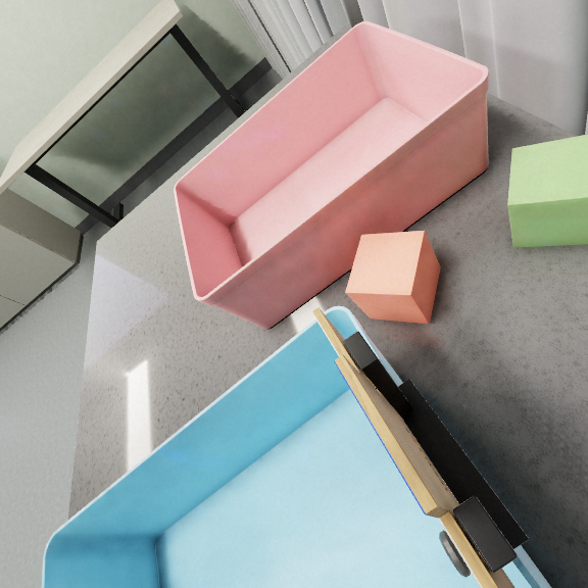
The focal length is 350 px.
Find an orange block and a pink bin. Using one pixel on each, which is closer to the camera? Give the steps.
Orange block: pixel (381, 275), depth ≈ 30.3 cm
Pink bin: pixel (341, 123), depth ≈ 51.6 cm
Depths: 30.3 < 51.6
Answer: orange block
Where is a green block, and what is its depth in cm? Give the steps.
Pixel: (560, 206)
Edge pixels: (555, 141), (560, 245)
Size in the image = √((560 − 555)² + (245 − 141)²) = 104 px
True size ≈ 8.4 cm
Distance = focal length × true size ÷ size in the image = 350 × 8.4 ÷ 104 = 28.3 cm
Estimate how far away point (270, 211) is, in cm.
52.5
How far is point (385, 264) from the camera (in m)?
0.30
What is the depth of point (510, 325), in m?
0.29
